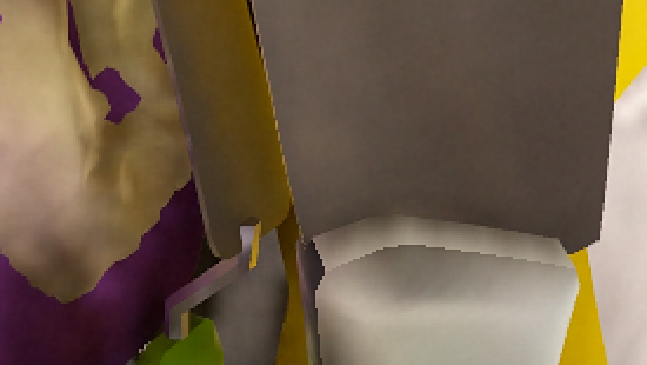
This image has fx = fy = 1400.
**Question:** What's the depth of the spot at x=156, y=281 in this frame? Use a full sentence.
**Answer:** The spot at x=156, y=281 is at a depth of 178 millimeters.

**Question:** How far is the spot at x=92, y=201 from where the picture was taken? Use a full sentence.
**Answer:** In this image, the depth of the spot at x=92, y=201 is roughly 161 millimeters.

**Question:** The spot at x=417, y=104 is how far from the camera? Use a full sentence.
**Answer:** The distance between the lens and the spot at x=417, y=104 is 119 millimeters.

**Question:** Give the depth of the spot at x=212, y=314 relative to the camera. Use a full sentence.
**Answer:** By my estimate, the spot at x=212, y=314 is 192 millimeters from the camera.

**Question:** The spot at x=563, y=255 is how far from the camera? Use a full sentence.
**Answer:** The camera depth at the spot at x=563, y=255 is 134 millimeters.

**Question:** What's the range from the camera to the spot at x=641, y=133? Use a full sentence.
**Answer:** The spot at x=641, y=133 lies at roughly 202 millimeters from the camera.

**Question:** In this picture, how far from the camera is the spot at x=591, y=260? Use a full sentence.
**Answer:** The spot at x=591, y=260 sits 205 millimeters from the camera.

